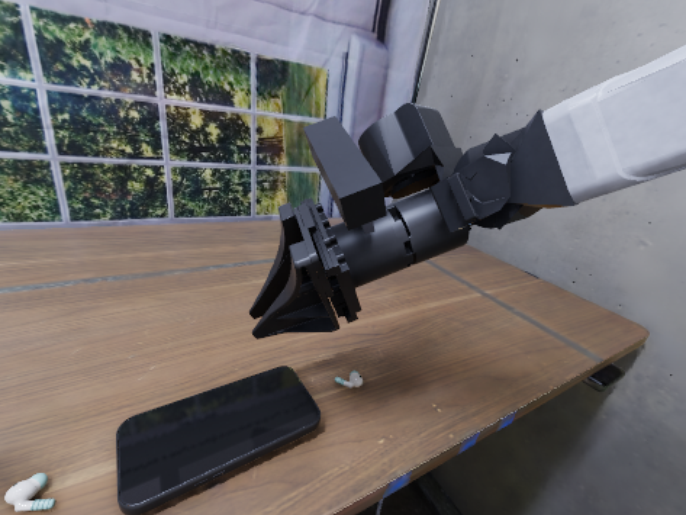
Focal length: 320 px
> Between pixel 203,295 and the earbud at 19,492, which is nearer the lens?
The earbud at 19,492
> how far is it pixel 662,169 to the earbud at 19,492
Measure in millimeters.
452mm
> Less than 1000mm between the lens and pixel 253,193? Answer yes or no.
Yes
> How far away does the black phone at 189,428 sit from the point where this was shot, in millimeters?
287mm
> Pixel 669,179 is how far from the camera, in millimeters?
583mm
> Which one is less deep in the scene, pixel 244,113 or pixel 662,169?
Pixel 662,169
> Is pixel 519,502 less than 400mm out from the lens? Answer yes or no.
No
> How far is pixel 203,295 located from the black phone at 189,428, in millimeters?
268mm
